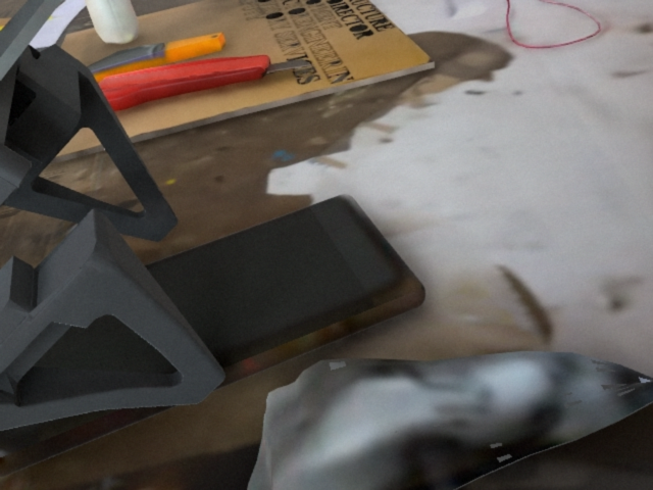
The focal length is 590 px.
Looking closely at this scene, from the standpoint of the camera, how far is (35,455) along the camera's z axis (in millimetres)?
200

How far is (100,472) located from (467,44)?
1.208 ft

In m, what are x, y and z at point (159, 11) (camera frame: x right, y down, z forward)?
(-0.175, -0.245, 0.617)

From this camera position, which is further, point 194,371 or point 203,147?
point 203,147

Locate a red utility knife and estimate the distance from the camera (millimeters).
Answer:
(236, 67), 418 millimeters

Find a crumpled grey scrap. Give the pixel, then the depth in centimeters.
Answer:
(534,405), 17.4 centimeters

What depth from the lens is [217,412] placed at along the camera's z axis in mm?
211

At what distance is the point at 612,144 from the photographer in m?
0.300

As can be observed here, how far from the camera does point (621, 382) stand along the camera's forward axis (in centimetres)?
17.7

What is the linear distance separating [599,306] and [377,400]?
102mm

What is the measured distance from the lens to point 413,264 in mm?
255

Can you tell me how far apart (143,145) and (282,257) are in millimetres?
186

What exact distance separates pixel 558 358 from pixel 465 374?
0.096 feet

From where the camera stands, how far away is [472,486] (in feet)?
0.573

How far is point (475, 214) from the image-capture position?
274 millimetres

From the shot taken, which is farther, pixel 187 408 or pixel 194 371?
pixel 187 408

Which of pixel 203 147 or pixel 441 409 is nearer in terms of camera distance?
pixel 441 409

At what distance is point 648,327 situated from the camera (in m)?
0.209

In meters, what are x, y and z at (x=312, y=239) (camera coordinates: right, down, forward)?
(-0.006, -0.002, 0.258)
